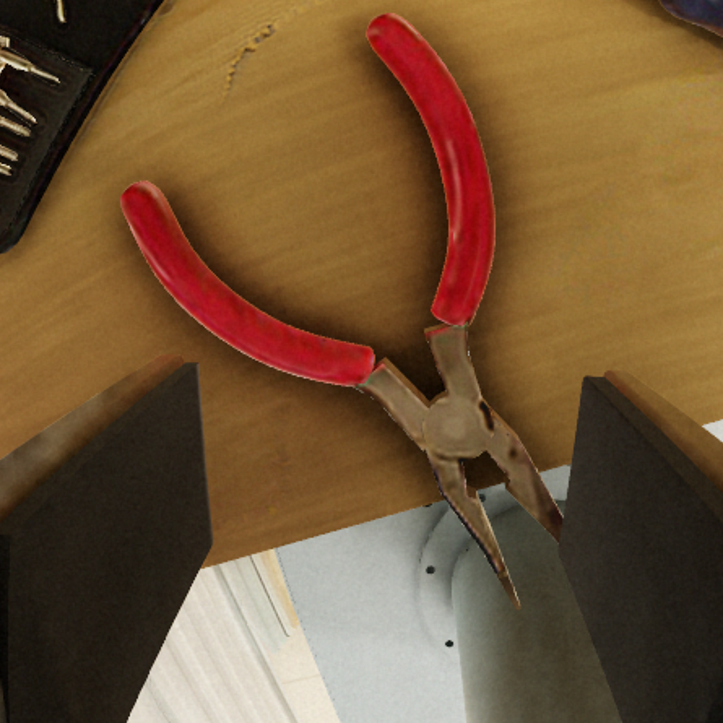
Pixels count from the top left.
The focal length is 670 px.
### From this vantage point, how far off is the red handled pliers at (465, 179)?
Around 11.8 cm

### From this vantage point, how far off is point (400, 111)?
Around 12.8 cm

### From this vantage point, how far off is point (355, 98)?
Around 12.8 cm

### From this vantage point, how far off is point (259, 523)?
Around 14.6 cm

